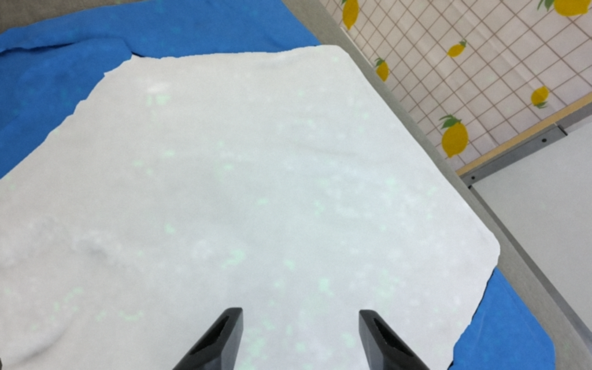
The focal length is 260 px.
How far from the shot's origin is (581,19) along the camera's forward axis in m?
0.55

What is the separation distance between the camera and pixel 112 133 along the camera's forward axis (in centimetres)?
17.9

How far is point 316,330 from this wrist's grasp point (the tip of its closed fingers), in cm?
9.6

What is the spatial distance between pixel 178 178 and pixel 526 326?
353 millimetres

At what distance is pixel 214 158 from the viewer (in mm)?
198

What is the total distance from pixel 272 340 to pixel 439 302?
0.15 m

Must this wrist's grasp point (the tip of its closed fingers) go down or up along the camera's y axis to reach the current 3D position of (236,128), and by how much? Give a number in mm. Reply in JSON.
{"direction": "up", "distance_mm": 90}

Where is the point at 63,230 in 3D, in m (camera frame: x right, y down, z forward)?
(-0.132, 0.026, 0.148)

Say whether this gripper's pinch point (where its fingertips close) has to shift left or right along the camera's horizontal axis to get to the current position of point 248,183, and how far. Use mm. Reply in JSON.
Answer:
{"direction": "left", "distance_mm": 38}

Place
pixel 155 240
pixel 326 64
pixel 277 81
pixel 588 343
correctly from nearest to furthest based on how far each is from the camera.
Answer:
pixel 155 240 < pixel 277 81 < pixel 326 64 < pixel 588 343

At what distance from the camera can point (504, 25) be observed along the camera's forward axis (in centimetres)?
64.3

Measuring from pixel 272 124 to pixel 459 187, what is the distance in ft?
0.93

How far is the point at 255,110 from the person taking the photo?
23.1cm

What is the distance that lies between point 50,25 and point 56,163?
12.2cm

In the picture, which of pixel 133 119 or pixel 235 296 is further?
pixel 133 119

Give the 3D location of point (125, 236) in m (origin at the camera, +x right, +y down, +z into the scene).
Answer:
(-0.101, 0.031, 0.155)

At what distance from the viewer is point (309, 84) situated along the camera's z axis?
28.6 centimetres

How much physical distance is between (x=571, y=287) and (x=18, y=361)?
1229mm

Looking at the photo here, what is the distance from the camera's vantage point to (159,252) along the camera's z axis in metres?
0.16

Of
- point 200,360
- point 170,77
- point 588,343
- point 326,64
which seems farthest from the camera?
point 588,343

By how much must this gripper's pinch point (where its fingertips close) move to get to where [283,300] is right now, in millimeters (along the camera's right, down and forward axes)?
(-10, 32, 80)

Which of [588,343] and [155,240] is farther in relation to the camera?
[588,343]

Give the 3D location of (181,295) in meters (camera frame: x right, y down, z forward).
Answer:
(-0.067, 0.065, 0.152)

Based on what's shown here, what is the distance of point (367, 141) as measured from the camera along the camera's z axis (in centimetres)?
28.4

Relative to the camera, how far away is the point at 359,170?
0.830 feet

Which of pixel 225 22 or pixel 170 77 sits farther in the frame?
pixel 225 22

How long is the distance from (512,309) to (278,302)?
253 millimetres
